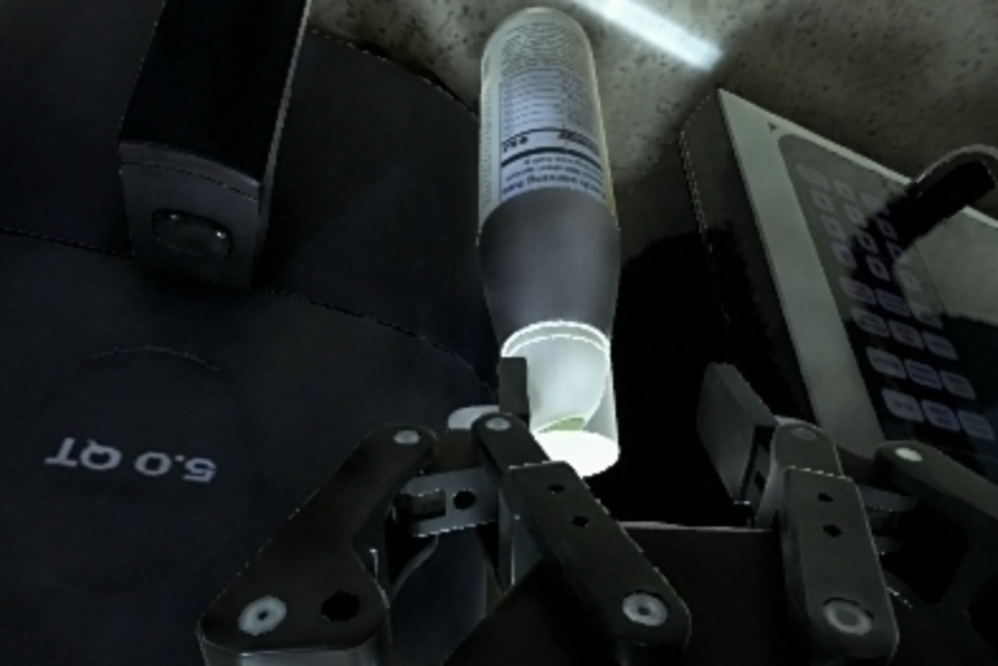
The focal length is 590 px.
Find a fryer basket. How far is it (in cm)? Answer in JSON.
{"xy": [231, 107], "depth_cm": 14.9}
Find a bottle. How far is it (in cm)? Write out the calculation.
Location: (525, 163)
Endpoints: (479, 178), (610, 178)
Size in the image = 610 - 479 = 131 px
Actual size ≈ 4.9 cm
Distance from the camera = focal length × actual size / size in the image = 590 × 4.9 / 131 = 22.1 cm
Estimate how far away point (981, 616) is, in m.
0.105
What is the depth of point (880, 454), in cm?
11.9
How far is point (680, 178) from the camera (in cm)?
28.1
